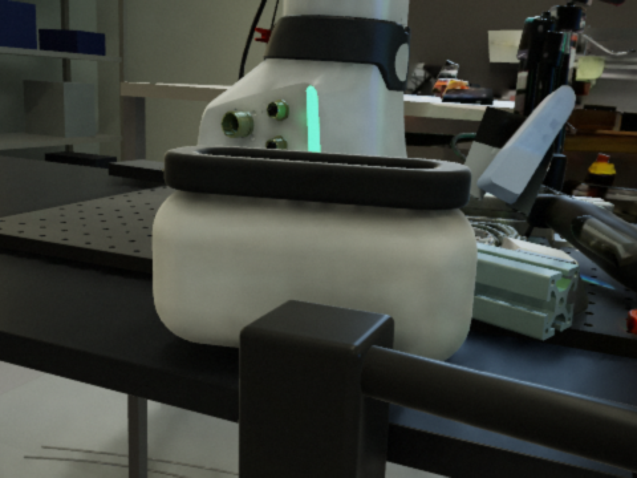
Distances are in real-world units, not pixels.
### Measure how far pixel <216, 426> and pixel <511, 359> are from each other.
1416 mm

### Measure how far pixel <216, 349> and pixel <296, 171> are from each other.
132 mm

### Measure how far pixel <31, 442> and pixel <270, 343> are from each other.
1540 mm

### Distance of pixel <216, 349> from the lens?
409 mm

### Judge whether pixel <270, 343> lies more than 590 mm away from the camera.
no

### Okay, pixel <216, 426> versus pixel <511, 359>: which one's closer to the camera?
pixel <511, 359>

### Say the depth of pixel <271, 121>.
568 mm

